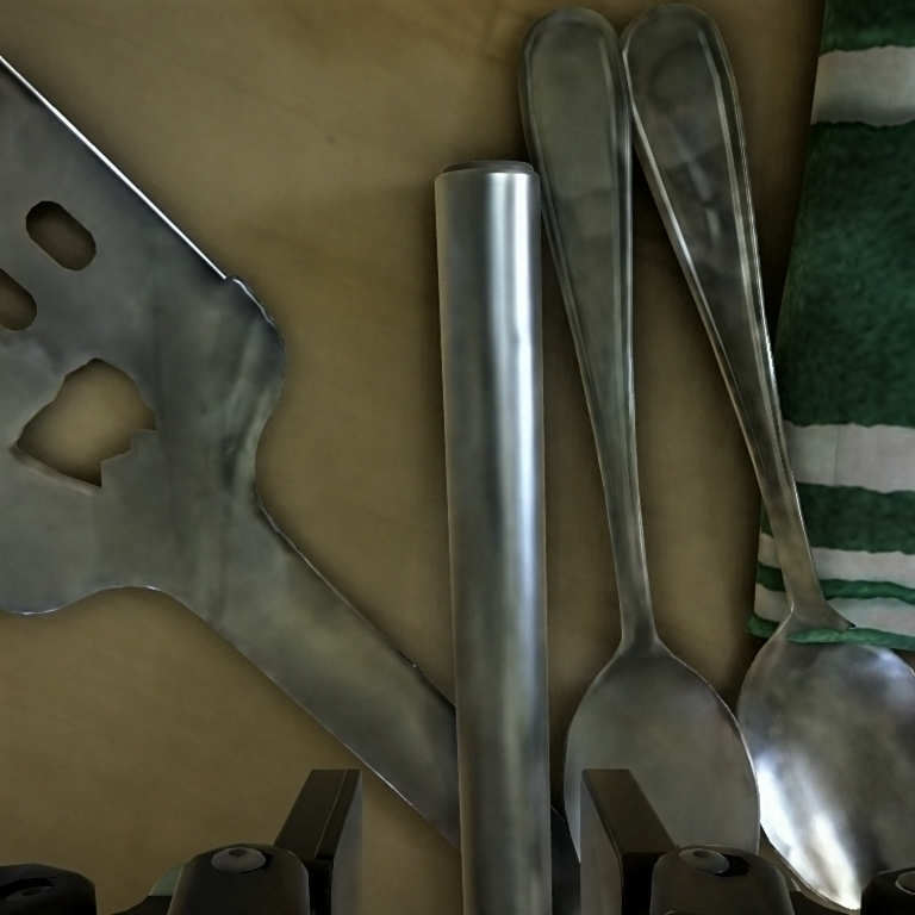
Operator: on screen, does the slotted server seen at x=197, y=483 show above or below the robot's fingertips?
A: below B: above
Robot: B
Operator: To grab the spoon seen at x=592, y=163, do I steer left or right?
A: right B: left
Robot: A
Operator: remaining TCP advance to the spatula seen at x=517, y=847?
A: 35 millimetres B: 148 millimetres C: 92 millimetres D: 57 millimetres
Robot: D
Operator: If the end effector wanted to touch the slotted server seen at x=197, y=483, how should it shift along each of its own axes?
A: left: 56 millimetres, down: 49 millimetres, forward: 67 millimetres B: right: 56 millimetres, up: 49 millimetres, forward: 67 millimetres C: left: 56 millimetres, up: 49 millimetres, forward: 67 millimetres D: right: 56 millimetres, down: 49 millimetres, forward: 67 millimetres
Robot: C
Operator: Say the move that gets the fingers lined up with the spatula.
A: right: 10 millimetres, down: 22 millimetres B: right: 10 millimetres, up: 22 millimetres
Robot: A
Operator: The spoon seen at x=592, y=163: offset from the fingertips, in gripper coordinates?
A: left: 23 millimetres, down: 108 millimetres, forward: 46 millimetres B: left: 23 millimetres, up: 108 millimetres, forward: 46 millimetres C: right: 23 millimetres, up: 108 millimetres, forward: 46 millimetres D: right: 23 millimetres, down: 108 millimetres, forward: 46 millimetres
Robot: C
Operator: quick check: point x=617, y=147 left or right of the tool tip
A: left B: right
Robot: B
